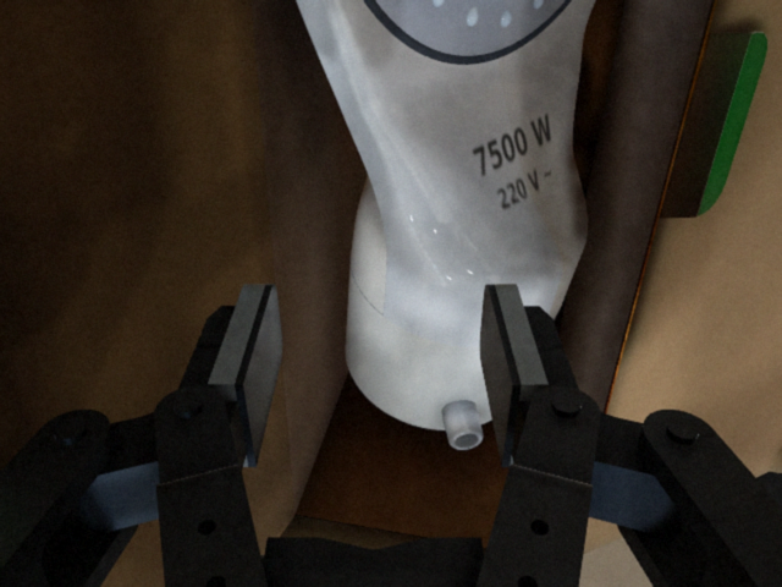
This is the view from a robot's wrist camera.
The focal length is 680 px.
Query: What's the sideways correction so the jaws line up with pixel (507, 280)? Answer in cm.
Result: 4.6 cm right
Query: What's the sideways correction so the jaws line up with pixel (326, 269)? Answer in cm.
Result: 2.6 cm left
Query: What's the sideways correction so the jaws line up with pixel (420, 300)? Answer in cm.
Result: 1.4 cm right
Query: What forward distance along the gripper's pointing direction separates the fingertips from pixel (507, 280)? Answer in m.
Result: 0.085 m
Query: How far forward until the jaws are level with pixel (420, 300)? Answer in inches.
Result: 3.5 in
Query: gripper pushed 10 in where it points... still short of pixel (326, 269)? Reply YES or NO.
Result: NO
